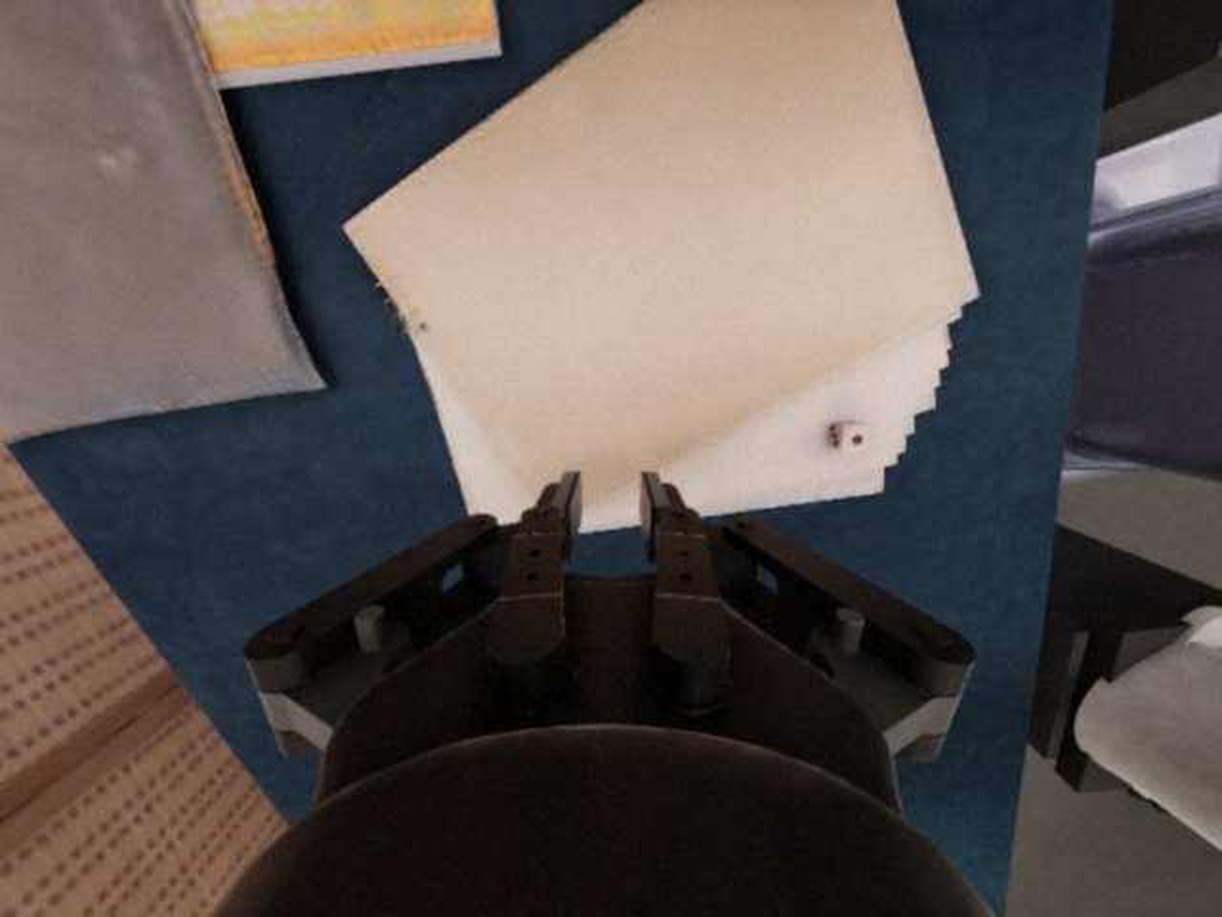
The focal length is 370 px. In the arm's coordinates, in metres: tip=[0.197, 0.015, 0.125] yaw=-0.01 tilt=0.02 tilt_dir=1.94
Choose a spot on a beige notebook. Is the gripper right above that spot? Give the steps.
Beige notebook: at (545, 268)
Going straight down, the gripper lands at: (612, 443)
Offset right in the image ≈ -0.039 m
Offset up in the image ≈ 0.103 m
Image right, in the arm's axes = (cos(yaw), sin(yaw)) = (cos(-0.01), sin(-0.01)) = (1.000, -0.010)
Image up, in the arm's axes = (-sin(yaw), cos(yaw)) = (0.010, 1.000)
Move = offset right × image right + offset up × image up = -0.039 × (1.000, -0.010) + 0.103 × (0.010, 1.000) = (-0.038, 0.103) m
Goal = tip + move = (0.197, 0.015) + (-0.038, 0.103) = (0.159, 0.118) m
Distance to move = √((-0.038)² + 0.103²) = 0.110 m
Lined up (within 0.02 m)? 0.110 ≥ 0.02, so no
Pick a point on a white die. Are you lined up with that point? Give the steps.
White die: at (860, 438)
Going straight down, the gripper lands at: (612, 443)
Offset right in the image ≈ 0.150 m
Offset up in the image ≈ 0.007 m
Image right, in the arm's axes = (cos(yaw), sin(yaw)) = (cos(-0.01), sin(-0.01)) = (1.000, -0.010)
Image up, in the arm's axes = (-sin(yaw), cos(yaw)) = (0.010, 1.000)
Move = offset right × image right + offset up × image up = 0.150 × (1.000, -0.010) + 0.007 × (0.010, 1.000) = (0.150, 0.005) m
Goal = tip + move = (0.197, 0.015) + (0.150, 0.005) = (0.347, 0.020) m
Distance to move = √(0.150² + 0.005²) = 0.150 m
Lined up (within 0.02 m)? 0.150 ≥ 0.02, so no
